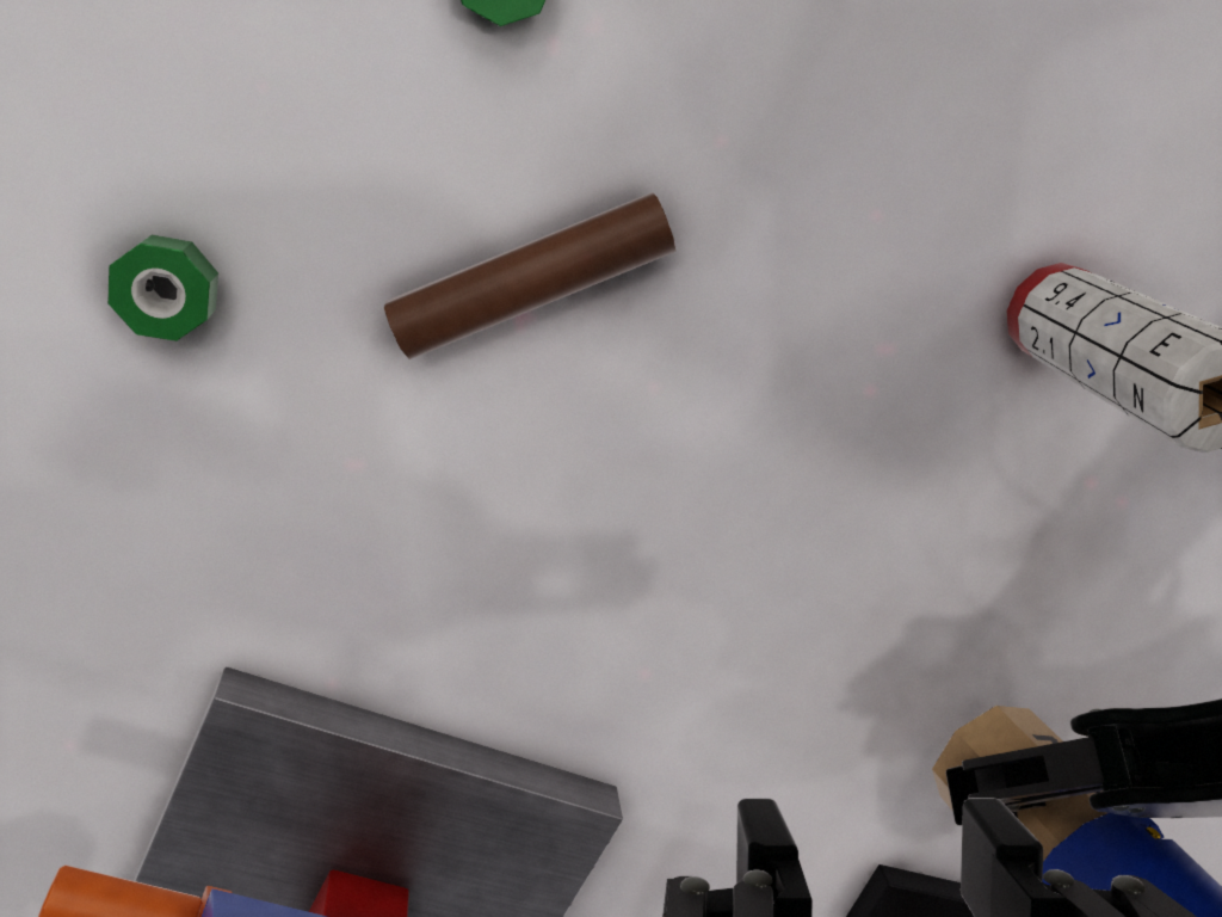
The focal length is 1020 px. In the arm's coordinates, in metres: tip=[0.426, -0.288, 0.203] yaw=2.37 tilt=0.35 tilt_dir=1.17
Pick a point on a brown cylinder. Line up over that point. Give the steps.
Brown cylinder: pixel (529, 284)
Going straight down, the gripper lands at: (682, 464)
Error right in the image ≈ -0.049 m
Error up in the image ≈ 0.066 m
Image right, in the arm's axes = (cos(yaw), sin(yaw)) = (cos(2.37), sin(2.37)) = (-0.717, 0.697)
Image up, in the arm's axes = (-sin(yaw), cos(yaw)) = (-0.697, -0.717)
Move = error right × image right + error up × image up = -0.049 × (-0.717, 0.697) + 0.066 × (-0.697, -0.717) = (-0.011, -0.081) m
New position = tip + move = (0.426, -0.288) + (-0.011, -0.081) = (0.415, -0.369) m
Distance to move = √((-0.011)² + (-0.081)²) = 0.082 m
Lined up to begin with (within 0.02 m)? 0.082 ≥ 0.02, so no
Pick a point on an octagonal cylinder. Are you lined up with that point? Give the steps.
Octagonal cylinder: pixel (1148, 337)
Going straight down, the gripper lands at: (682, 464)
Error right in the image ≈ 0.109 m
Error up in the image ≈ 0.059 m
Image right, in the arm's axes = (cos(yaw), sin(yaw)) = (cos(2.37), sin(2.37)) = (-0.717, 0.697)
Image up, in the arm's axes = (-sin(yaw), cos(yaw)) = (-0.697, -0.717)
Move = error right × image right + error up × image up = 0.109 × (-0.717, 0.697) + 0.059 × (-0.697, -0.717) = (-0.119, 0.034) m
New position = tip + move = (0.426, -0.288) + (-0.119, 0.034) = (0.307, -0.254) m
Distance to move = √((-0.119)² + 0.034²) = 0.124 m
Lined up (within 0.02 m)? 0.124 ≥ 0.02, so no
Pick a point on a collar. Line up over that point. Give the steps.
Collar: pixel (149, 311)
Going straight down, the gripper lands at: (682, 464)
Error right in the image ≈ -0.155 m
Error up in the image ≈ 0.062 m
Image right, in the arm's axes = (cos(yaw), sin(yaw)) = (cos(2.37), sin(2.37)) = (-0.717, 0.697)
Image up, in the arm's axes = (-sin(yaw), cos(yaw)) = (-0.697, -0.717)
Move = error right × image right + error up × image up = -0.155 × (-0.717, 0.697) + 0.062 × (-0.697, -0.717) = (0.068, -0.152) m
New position = tip + move = (0.426, -0.288) + (0.068, -0.152) = (0.494, -0.440) m
Distance to move = √(0.068² + (-0.152)²) = 0.167 m
Lined up to begin with (within 0.02 m)? 0.167 ≥ 0.02, so no
